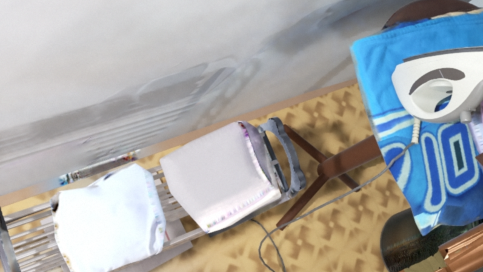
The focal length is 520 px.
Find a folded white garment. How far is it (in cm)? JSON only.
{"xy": [106, 213], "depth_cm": 96.0}
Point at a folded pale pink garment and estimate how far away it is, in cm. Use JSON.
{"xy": [202, 171], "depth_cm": 108.6}
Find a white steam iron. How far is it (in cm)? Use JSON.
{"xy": [472, 68], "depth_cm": 94.5}
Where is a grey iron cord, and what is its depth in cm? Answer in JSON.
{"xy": [374, 178], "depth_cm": 107.7}
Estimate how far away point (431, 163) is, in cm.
109.4
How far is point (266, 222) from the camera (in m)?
1.84
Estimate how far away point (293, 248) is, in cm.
185.2
